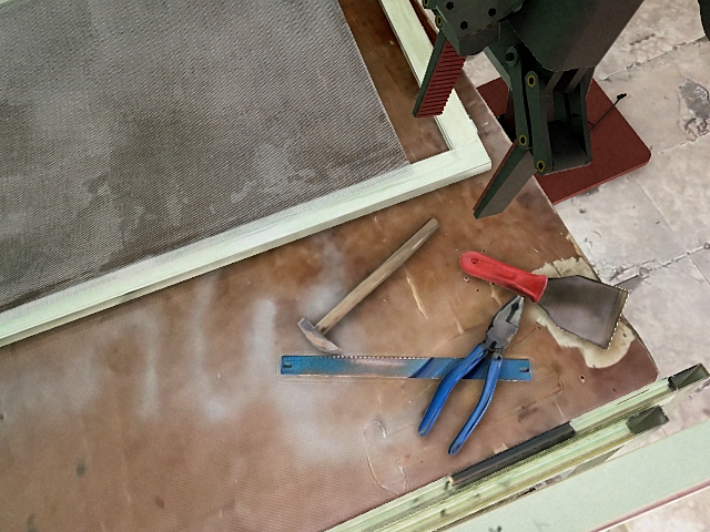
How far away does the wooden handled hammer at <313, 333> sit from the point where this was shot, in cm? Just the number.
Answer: 77.0
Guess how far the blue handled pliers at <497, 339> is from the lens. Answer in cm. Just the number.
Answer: 73.0
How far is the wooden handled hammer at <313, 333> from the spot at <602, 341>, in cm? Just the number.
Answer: 35.6
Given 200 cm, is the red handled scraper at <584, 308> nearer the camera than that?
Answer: Yes
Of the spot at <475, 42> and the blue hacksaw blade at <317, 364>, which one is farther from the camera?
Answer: blue hacksaw blade at <317, 364>
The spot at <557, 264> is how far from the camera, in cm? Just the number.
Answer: 77.3
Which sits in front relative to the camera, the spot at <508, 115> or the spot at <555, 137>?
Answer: spot at <555, 137>
